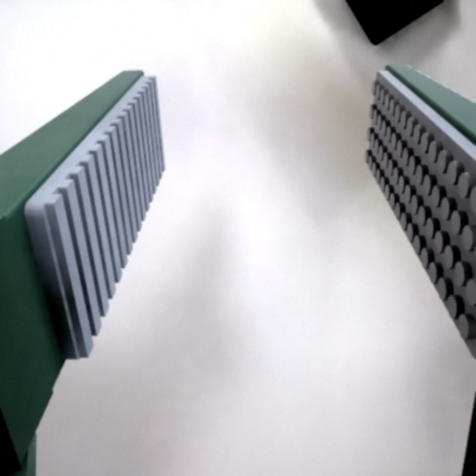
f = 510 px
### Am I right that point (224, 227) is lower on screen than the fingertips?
yes

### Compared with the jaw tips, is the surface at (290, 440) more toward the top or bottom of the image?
bottom

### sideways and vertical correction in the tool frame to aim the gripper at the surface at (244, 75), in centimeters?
0.6 left, 1.8 down

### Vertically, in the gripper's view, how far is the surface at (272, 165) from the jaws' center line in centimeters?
5.6 down

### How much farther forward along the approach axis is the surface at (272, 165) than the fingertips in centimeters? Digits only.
12.0

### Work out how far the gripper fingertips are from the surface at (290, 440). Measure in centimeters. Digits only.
16.2

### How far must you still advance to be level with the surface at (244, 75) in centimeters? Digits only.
14.1

